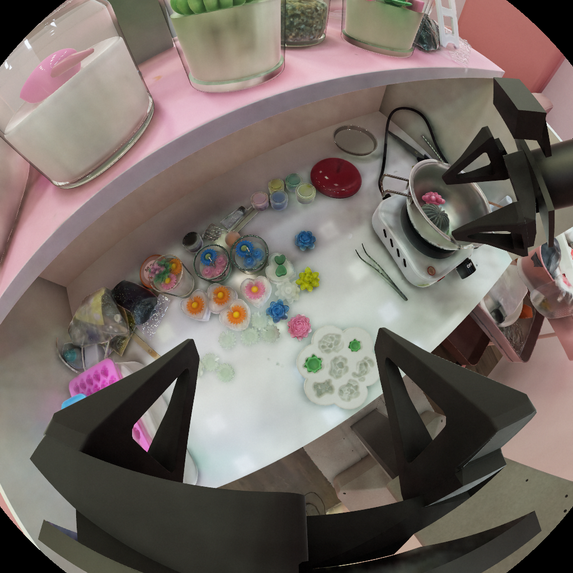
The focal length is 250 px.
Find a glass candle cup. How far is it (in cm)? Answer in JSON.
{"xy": [252, 249], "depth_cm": 36.1}
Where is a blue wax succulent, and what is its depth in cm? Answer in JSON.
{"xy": [280, 311], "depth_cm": 35.9}
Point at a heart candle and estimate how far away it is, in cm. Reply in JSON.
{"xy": [240, 312], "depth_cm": 35.1}
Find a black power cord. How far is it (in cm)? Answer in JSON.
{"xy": [432, 134], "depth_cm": 39.8}
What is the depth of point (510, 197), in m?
0.32
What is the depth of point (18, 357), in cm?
19.8
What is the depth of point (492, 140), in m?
0.14
